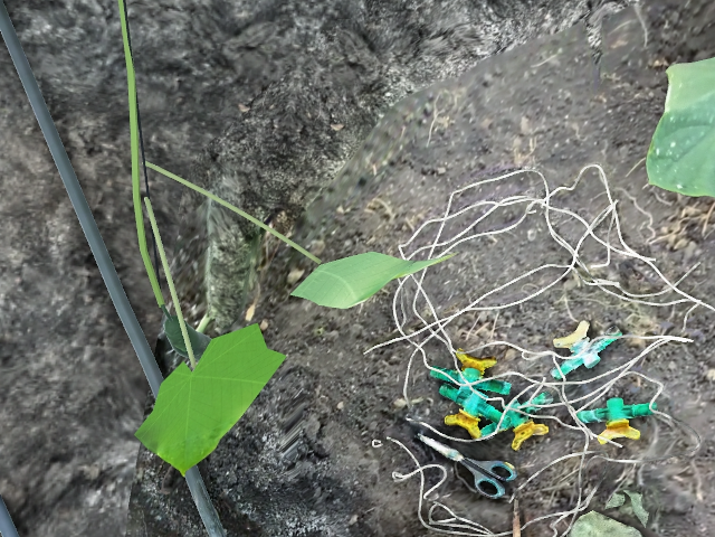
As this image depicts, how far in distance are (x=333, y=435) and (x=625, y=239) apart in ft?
1.469

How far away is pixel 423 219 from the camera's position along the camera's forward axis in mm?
2599

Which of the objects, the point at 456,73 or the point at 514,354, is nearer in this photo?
the point at 514,354

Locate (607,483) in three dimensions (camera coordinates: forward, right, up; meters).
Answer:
(2.427, 0.301, -0.259)

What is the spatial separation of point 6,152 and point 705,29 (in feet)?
2.970

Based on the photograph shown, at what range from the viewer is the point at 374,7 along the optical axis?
2.748 metres

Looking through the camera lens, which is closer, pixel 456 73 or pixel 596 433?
pixel 596 433

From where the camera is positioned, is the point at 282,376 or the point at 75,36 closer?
the point at 282,376

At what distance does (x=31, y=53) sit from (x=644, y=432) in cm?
93.5

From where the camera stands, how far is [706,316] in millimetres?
2491

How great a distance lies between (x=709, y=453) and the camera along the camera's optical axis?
2.426m

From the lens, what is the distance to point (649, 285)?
8.260 ft

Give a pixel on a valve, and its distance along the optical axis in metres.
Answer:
[521, 431], 2.459 metres

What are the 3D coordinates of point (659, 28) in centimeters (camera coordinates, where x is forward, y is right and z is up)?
(259.8, 39.0, 30.9)

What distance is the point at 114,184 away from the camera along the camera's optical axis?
8.381ft

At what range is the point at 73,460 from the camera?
7.835 feet

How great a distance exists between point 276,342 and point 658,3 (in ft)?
2.183

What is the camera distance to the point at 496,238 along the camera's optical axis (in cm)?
257.8

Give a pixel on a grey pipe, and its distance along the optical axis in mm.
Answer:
[82, 214], 2503 mm
